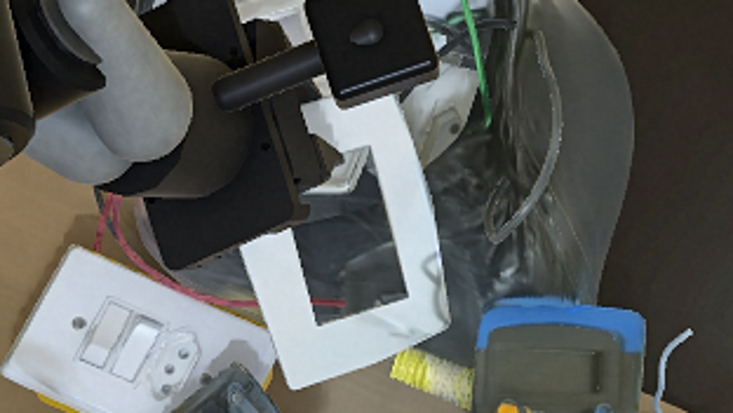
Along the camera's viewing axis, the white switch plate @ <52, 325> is 102.7 cm out.
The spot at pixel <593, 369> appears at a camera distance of 101.3 cm.
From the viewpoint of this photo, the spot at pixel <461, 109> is 106.5 cm away.
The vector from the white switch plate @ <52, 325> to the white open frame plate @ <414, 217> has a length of 18.0 cm.
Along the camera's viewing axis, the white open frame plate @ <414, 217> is 97.4 cm out.
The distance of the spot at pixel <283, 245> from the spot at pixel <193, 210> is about 8.6 cm.
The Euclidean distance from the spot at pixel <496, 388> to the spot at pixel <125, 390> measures 16.8 cm.
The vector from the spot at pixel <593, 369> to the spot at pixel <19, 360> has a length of 26.0 cm.
